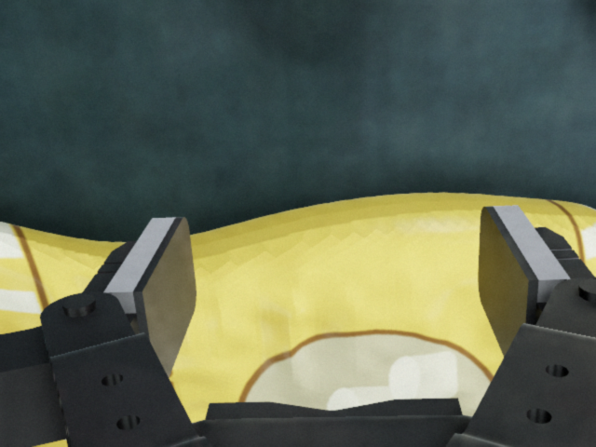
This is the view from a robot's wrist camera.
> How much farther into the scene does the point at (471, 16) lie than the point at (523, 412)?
13.7 cm
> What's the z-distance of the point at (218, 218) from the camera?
25.3 cm
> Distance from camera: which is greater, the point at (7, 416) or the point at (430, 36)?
the point at (430, 36)
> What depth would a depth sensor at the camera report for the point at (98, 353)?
9.0 cm
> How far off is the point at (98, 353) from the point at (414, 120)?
16.2 cm
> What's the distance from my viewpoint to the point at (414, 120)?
23.0 cm
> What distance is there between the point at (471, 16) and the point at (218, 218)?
10.8 cm
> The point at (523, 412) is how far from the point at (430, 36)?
16.1 cm
